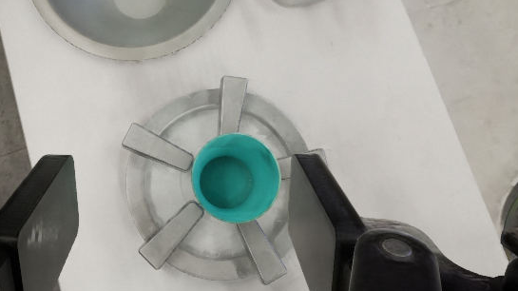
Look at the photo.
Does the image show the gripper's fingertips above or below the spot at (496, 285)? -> In the image, the gripper's fingertips are above the spot at (496, 285).
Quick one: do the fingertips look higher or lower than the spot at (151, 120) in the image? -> The fingertips are lower in the image.
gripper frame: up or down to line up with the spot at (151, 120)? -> For pointing at the spot at (151, 120), the required vertical shift in the gripper frame is down.
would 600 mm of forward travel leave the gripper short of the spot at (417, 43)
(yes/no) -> No
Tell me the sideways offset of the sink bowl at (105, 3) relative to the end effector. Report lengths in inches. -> Something like 3.0 in left.
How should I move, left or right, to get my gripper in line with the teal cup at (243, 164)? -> The answer is right.
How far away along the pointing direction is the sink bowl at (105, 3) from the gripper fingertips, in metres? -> Around 0.321 m to go.
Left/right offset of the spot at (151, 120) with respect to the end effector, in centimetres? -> 2.7 cm left, more or less.
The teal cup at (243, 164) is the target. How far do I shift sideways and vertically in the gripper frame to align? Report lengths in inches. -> It's 1.4 in right and 3.2 in down in the gripper's frame.
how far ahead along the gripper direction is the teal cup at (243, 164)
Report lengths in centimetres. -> The teal cup at (243, 164) is 18.7 cm ahead.
